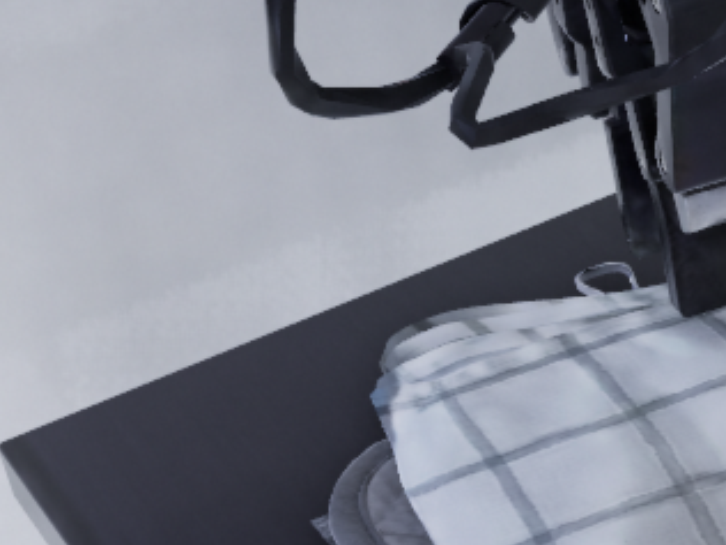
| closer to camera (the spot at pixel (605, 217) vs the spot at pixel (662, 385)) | the spot at pixel (662, 385) |
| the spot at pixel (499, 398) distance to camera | 49.6 cm |
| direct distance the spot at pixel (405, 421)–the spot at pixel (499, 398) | 2.4 cm |
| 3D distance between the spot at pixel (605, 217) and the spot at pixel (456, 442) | 15.3 cm |
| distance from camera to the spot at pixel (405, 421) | 50.2 cm |
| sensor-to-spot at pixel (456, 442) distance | 48.3 cm |
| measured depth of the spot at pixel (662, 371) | 48.9 cm |
